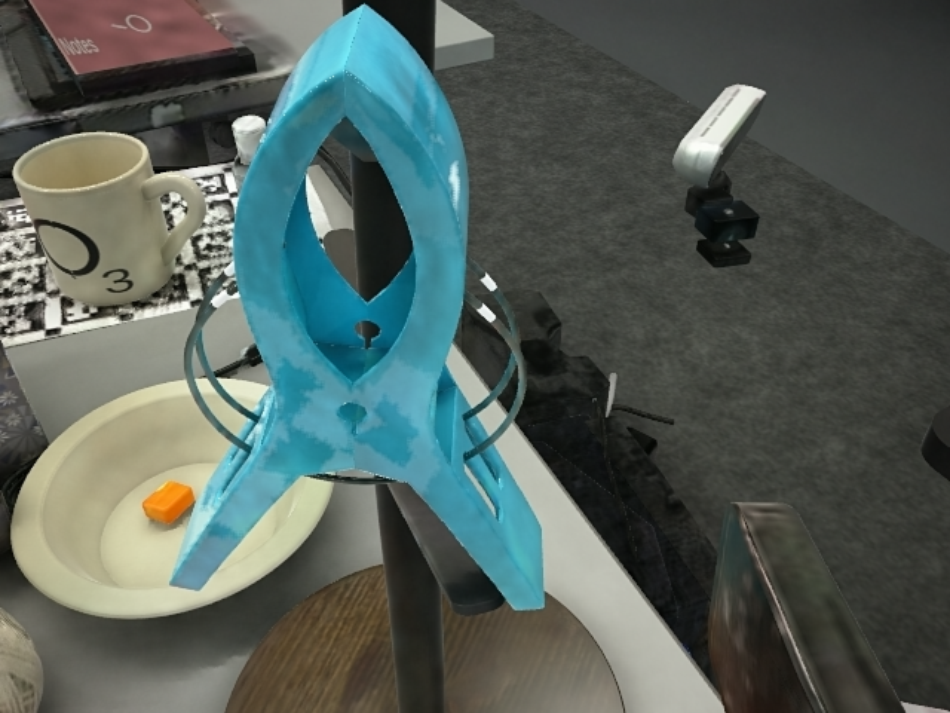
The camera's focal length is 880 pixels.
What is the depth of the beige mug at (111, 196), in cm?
62.7
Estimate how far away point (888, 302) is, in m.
1.883
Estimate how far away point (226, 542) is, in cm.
17.1
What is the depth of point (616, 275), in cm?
195.6
